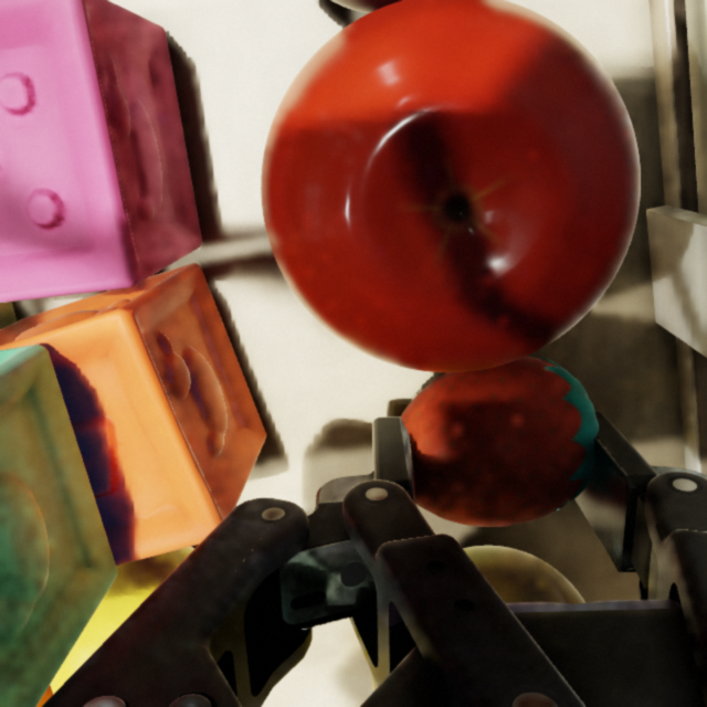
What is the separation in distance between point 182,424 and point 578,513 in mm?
118

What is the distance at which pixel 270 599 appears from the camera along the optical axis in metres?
0.119

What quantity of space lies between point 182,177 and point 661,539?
0.438 feet

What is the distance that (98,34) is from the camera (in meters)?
0.130

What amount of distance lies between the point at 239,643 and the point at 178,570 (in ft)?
0.047

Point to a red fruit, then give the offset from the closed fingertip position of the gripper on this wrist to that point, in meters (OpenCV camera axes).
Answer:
[460,114], offset (-0.016, -0.061, -0.063)

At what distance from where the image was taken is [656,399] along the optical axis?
0.620ft

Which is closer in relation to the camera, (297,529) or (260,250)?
(297,529)

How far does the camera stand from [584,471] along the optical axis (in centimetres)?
15.0

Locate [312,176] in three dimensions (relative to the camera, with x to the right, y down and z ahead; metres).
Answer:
(-0.007, -0.030, 0.118)

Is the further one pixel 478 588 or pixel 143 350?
pixel 143 350

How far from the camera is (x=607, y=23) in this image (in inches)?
6.38

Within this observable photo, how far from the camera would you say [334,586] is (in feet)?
0.396

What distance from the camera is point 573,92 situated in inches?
4.41

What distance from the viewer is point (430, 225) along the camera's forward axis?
0.117 m

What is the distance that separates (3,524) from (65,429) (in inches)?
0.98

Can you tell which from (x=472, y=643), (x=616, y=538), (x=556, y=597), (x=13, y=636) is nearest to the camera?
(x=472, y=643)

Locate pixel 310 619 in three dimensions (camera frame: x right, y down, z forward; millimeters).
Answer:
(-7, 47, 121)
